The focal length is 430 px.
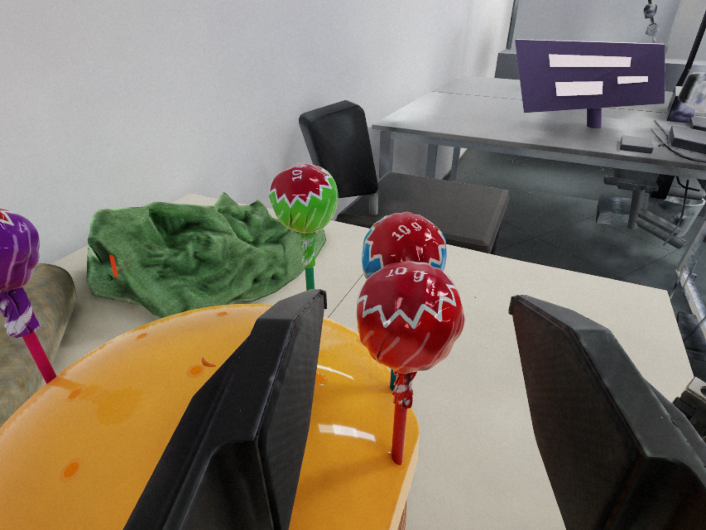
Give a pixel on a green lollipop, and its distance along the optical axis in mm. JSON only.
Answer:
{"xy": [312, 204], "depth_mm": 161}

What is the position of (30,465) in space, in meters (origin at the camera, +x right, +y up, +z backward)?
(-0.091, -0.057, -0.126)

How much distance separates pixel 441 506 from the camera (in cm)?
32.6

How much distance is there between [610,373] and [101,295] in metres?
0.61

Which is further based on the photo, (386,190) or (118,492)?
(386,190)

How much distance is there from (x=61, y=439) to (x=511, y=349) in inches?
17.18

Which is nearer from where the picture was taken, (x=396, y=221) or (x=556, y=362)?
(x=556, y=362)

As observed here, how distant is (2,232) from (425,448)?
334mm

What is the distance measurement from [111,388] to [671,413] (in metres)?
0.15

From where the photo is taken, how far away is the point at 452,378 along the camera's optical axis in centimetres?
43.7

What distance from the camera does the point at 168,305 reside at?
501mm

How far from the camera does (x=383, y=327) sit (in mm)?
97

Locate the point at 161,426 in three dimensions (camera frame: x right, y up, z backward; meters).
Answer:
(-0.054, -0.046, -0.126)

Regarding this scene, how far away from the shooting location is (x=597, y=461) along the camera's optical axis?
0.06 meters

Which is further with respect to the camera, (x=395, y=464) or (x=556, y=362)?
(x=395, y=464)

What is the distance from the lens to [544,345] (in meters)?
0.08

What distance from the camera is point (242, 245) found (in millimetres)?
560

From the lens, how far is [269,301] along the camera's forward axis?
1.820 feet

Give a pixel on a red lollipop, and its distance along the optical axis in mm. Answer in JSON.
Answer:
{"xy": [421, 325], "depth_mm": 94}
